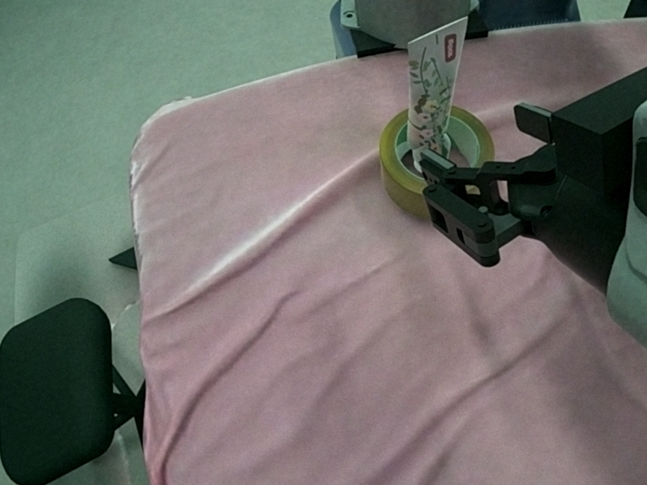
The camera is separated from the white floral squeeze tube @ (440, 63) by 32 cm.
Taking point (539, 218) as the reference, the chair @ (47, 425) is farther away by 47 cm.
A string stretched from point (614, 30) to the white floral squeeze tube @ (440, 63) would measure 40 cm.
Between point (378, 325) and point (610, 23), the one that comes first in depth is point (378, 325).
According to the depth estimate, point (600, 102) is 14 cm from the camera.
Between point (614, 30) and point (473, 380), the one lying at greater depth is point (614, 30).
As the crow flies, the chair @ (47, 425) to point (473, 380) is 74 cm.
